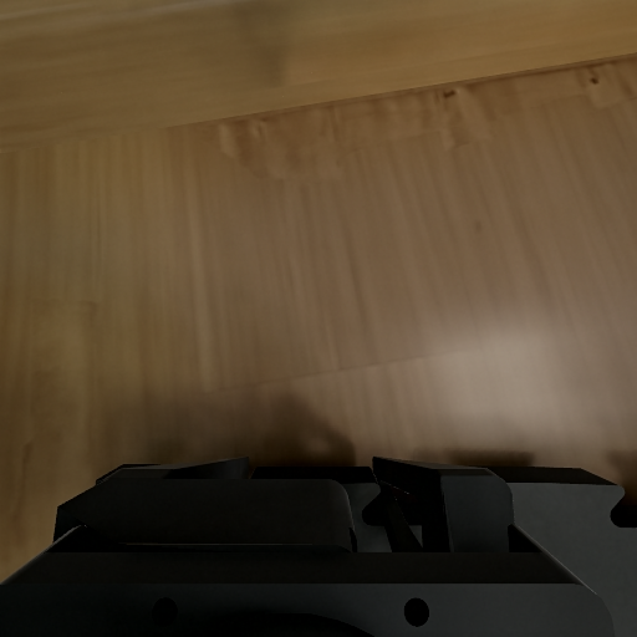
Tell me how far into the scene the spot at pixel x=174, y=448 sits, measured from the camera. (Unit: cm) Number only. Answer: 15.1
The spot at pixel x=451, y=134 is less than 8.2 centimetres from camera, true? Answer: no
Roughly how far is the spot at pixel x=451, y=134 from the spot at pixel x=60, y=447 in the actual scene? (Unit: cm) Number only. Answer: 35.7
